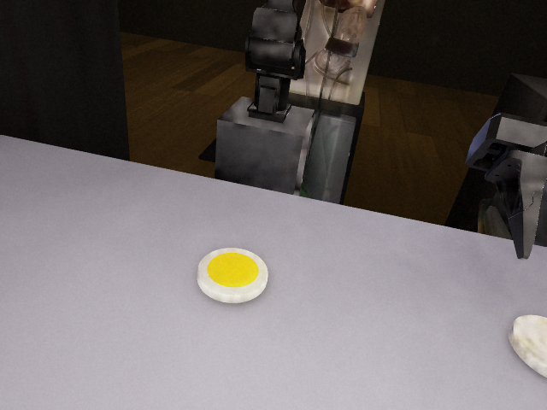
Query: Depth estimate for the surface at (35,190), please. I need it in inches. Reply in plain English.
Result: The surface at (35,190) appears at a camera distance of 15.3 inches.
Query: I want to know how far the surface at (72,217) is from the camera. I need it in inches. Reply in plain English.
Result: The range from the camera to the surface at (72,217) is 14.1 inches.
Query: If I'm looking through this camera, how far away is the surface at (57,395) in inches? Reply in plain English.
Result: The distance from the camera to the surface at (57,395) is 8.6 inches.
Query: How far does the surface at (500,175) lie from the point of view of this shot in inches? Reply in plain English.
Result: The range from the camera to the surface at (500,175) is 12.5 inches.
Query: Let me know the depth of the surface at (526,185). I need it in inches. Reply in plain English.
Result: From the viewpoint of this photo, the surface at (526,185) is 11.4 inches away.
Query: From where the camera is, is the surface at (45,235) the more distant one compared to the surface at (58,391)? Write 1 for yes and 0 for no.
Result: 1
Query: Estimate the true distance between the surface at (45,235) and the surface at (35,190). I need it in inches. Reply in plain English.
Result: The distance separating the surface at (45,235) and the surface at (35,190) is roughly 3.2 inches.
